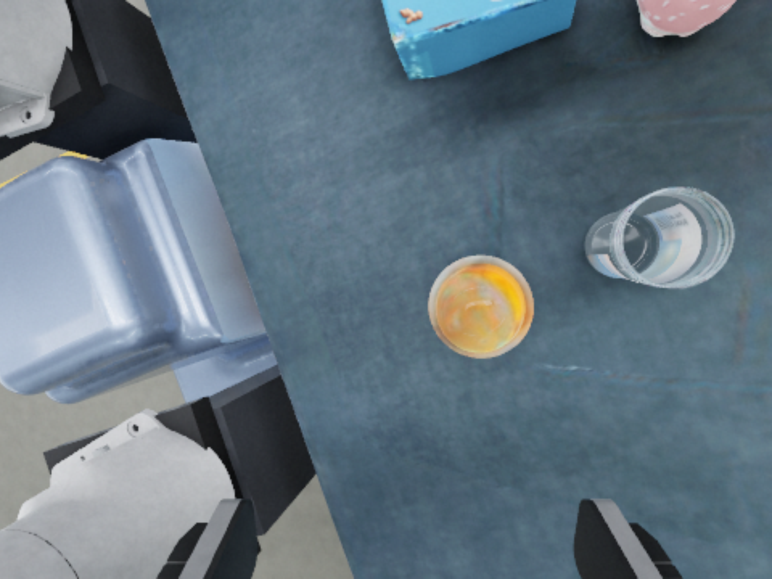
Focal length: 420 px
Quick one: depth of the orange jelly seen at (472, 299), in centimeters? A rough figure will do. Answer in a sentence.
From where the picture was taken, the orange jelly seen at (472, 299) is about 32 centimeters away.
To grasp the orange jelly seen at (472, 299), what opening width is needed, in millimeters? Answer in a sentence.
A gripper closing on the orange jelly seen at (472, 299) needs an opening of about 90 millimeters.
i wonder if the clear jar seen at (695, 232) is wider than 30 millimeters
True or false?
True
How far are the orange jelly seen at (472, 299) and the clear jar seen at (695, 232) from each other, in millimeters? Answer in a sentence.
The distance from the orange jelly seen at (472, 299) to the clear jar seen at (695, 232) is 147 millimeters.
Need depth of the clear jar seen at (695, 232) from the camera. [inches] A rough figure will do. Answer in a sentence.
The estimated depth of the clear jar seen at (695, 232) from the camera is 10 inches.
